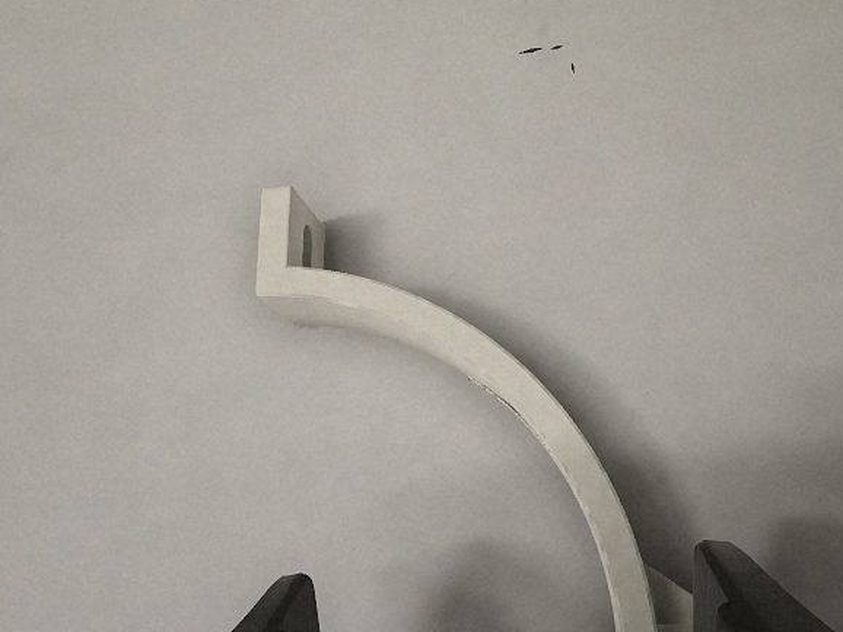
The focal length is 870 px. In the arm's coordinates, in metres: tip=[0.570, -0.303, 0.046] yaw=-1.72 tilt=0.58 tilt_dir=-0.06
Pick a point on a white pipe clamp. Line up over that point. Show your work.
White pipe clamp: pixel (661, 603)
Spot straight below the gripper: (526, 596)
Error right in the picture: about 0.020 m
Error up in the picture: about -0.001 m
Picture right, in the arm's axes = (cos(yaw), sin(yaw)) = (cos(-1.72), sin(-1.72)) = (-0.149, -0.989)
Picture up, in the arm's axes = (-sin(yaw), cos(yaw)) = (0.989, -0.149)
Move = error right * picture right + error up * picture up = 0.020 * (-0.149, -0.989) + (-0.001) * (0.989, -0.149) = (-0.004, -0.020) m
New position = tip + move = (0.570, -0.303) + (-0.004, -0.020) = (0.566, -0.323) m
Length of the move = sqrt((-0.004)^2 + (-0.020)^2) = 0.02040 m
Lined up to begin with (within 0.02 m)? 0.02040 >= 0.02, so no
